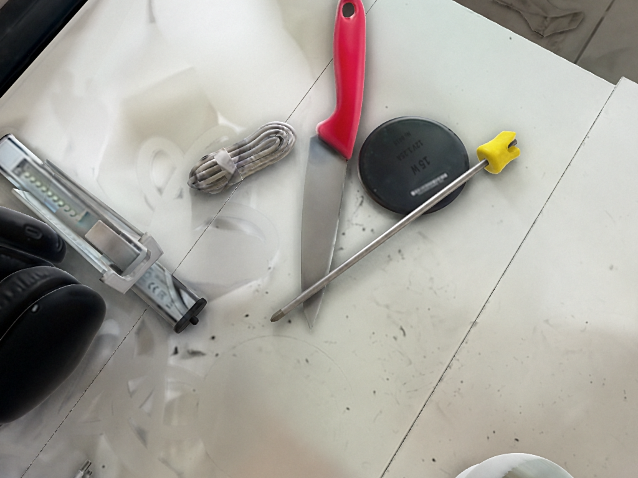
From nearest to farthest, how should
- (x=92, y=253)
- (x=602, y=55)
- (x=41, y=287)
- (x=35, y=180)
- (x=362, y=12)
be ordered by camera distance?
(x=41, y=287), (x=92, y=253), (x=35, y=180), (x=362, y=12), (x=602, y=55)

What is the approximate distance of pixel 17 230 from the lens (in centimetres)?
49.2

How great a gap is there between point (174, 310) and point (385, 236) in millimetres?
166

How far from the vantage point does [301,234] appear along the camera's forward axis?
0.561 metres

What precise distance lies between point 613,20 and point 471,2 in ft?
1.101

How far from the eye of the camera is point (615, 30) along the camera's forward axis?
1.720 metres

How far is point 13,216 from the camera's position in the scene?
1.635ft

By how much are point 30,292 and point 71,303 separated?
2.6 cm

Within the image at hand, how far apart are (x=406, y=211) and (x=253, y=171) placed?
123 mm

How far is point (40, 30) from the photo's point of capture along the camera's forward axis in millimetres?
626

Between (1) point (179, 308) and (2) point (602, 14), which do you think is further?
(2) point (602, 14)

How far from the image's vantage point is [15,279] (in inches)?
18.78

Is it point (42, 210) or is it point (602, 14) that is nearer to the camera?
point (42, 210)

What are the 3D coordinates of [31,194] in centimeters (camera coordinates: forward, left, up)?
(56.7, 22.3, 3.5)

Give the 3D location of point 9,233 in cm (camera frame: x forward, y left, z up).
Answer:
(48.9, 20.7, 0.4)

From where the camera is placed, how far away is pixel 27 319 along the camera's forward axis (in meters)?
0.464

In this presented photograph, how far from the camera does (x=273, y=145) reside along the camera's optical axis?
1.864 feet
